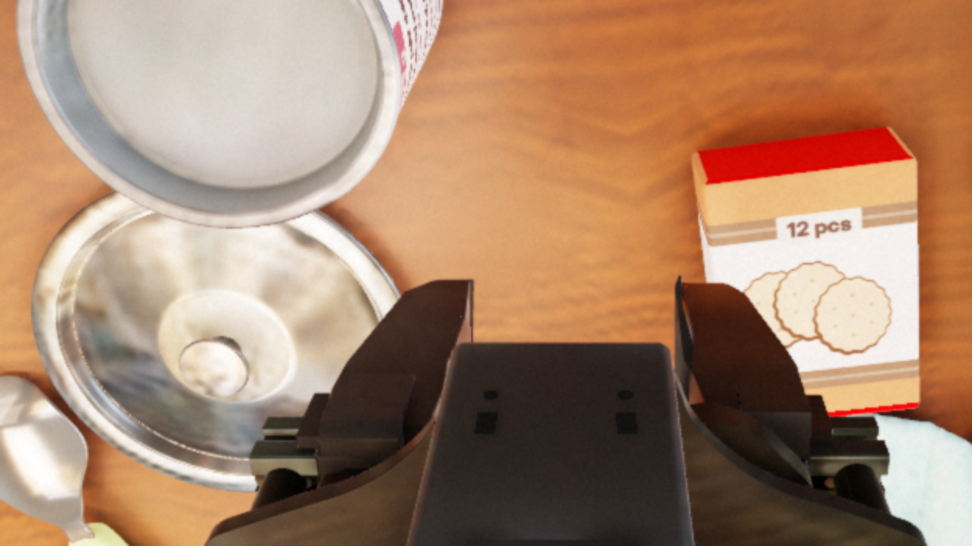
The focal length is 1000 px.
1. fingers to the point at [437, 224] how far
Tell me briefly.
The point at [437, 224] lies roughly 0.063 m from the fingertips.
